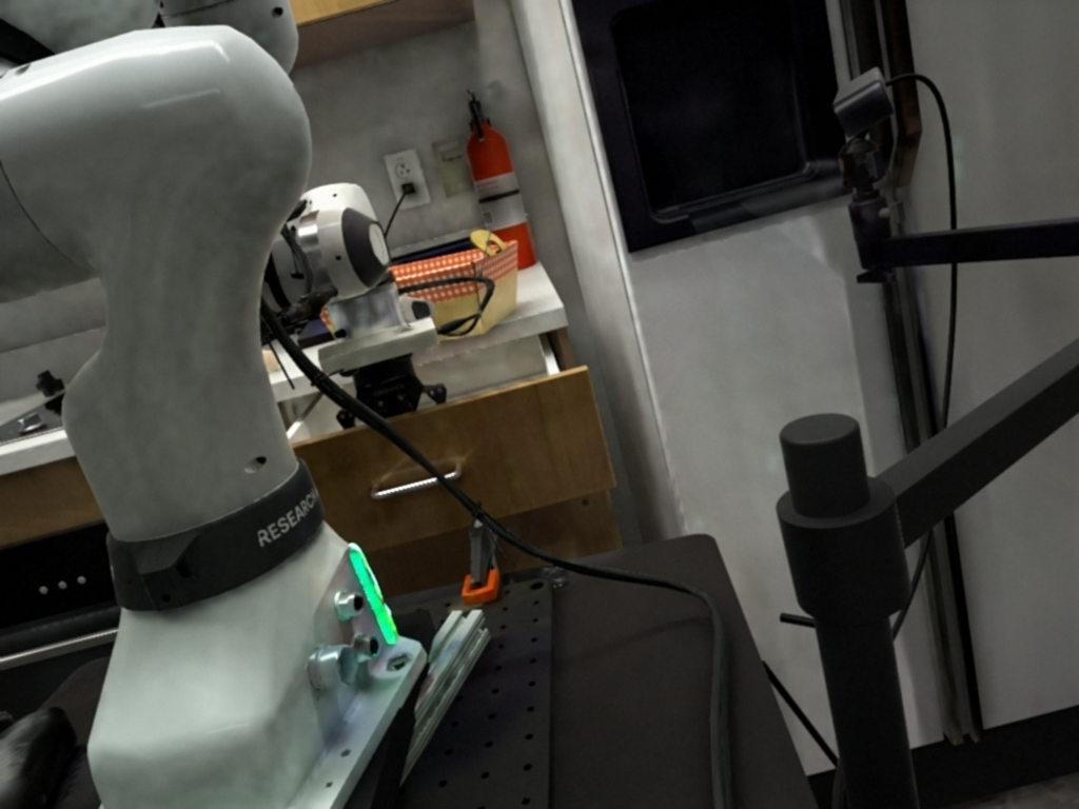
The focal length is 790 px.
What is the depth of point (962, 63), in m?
0.925
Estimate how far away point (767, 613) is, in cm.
110.0
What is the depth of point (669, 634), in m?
0.564
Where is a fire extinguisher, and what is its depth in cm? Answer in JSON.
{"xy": [494, 203], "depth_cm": 159.4}
